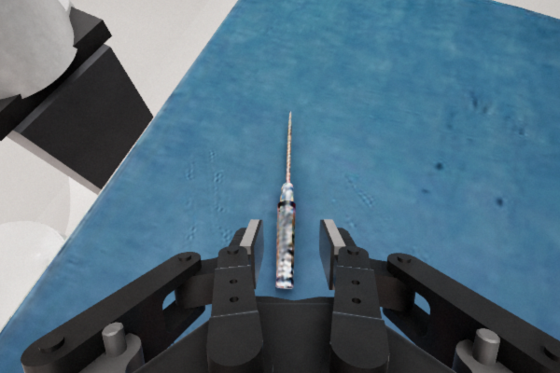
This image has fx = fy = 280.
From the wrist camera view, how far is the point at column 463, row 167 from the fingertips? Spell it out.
twenty-two centimetres
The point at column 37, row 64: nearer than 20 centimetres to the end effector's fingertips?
no
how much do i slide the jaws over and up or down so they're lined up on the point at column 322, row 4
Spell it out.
four centimetres to the right / twenty-one centimetres up
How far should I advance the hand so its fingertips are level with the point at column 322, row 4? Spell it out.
twenty-eight centimetres
